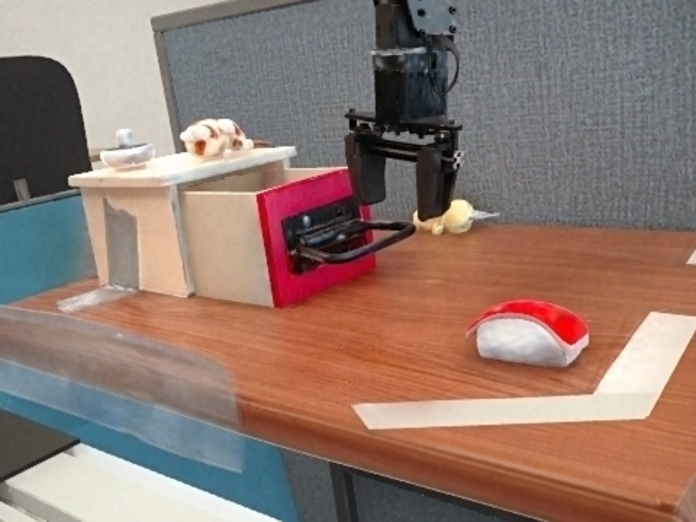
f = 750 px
What distance separates the white stuffed toy at <209, 142> from the camera? In inches, please.
=> 26.2 inches.
What distance separates the drawer at <305, 232> from the camera? In inches, please.
=> 22.5 inches.
What distance separates the surface at <369, 151> from the camera? In inches, please.
=> 21.0 inches.
